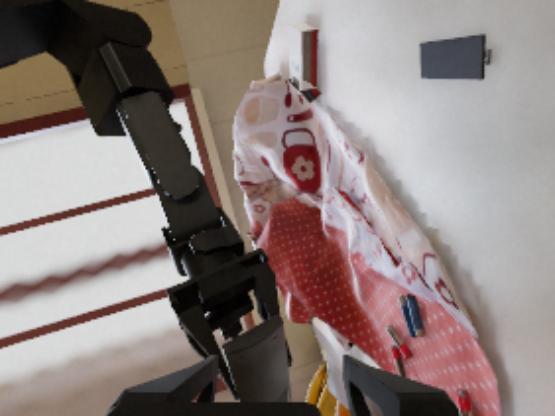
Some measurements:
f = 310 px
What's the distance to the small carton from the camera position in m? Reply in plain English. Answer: The small carton appears at a camera distance of 0.420 meters.
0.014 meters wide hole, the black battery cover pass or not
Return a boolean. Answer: False
